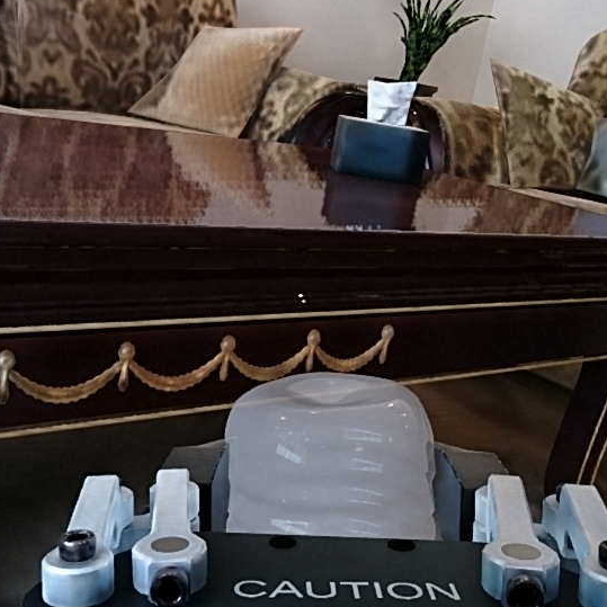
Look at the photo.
* **the dark tissue box at column 400, row 144 camera depth:** 1.35 meters.
* **distance from the dark tissue box at column 400, row 144 to the point at column 491, row 217:** 0.28 meters.
* **the point at column 416, row 259 distance to camera:** 0.93 meters.
* **depth to the point at column 1, row 545:** 1.08 meters.
* **the point at column 466, row 336 vs the point at column 10, row 212 nearer:** The point at column 10, row 212.
* **the point at column 491, row 217 distance from viewpoint:** 1.13 meters.
* **measured depth of the point at column 491, row 208:** 1.23 meters.
* **Euclidean the point at column 416, row 259–the point at column 1, row 545:** 0.66 meters.
